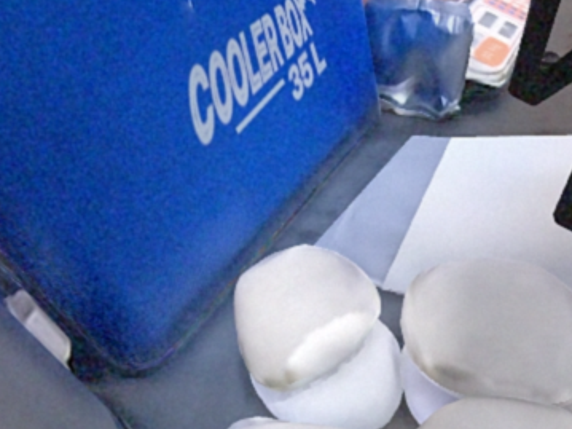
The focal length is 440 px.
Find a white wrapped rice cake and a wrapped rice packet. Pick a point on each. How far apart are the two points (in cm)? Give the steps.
White wrapped rice cake: pixel (547, 327), depth: about 20.9 cm
Wrapped rice packet: pixel (292, 313), depth: about 26.3 cm
Difference across the image: about 12.7 cm
Depth difference = 26.3 - 20.9 = 5.4 cm
Total distance = sqrt(difference across the image^2 + depth difference^2) = sqrt(12.7^2 + 5.4^2) = 13.8 cm
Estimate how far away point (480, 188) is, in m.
0.433
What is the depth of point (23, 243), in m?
0.265
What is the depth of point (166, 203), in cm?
33.3
